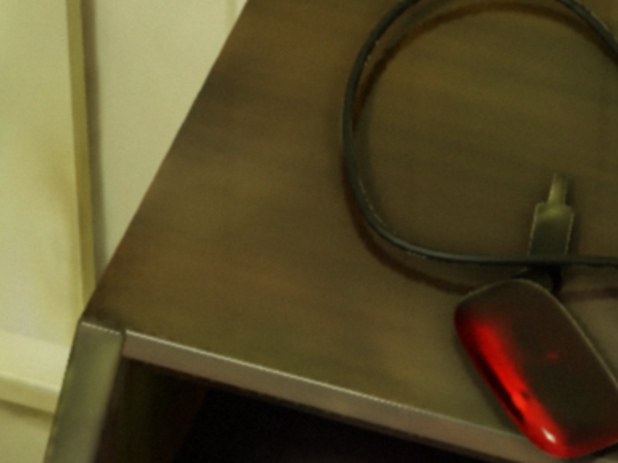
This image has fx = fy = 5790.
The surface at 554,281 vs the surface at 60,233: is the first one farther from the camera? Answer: no
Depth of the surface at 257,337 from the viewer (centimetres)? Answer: 215
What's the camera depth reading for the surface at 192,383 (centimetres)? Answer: 227
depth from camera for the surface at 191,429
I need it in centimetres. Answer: 228
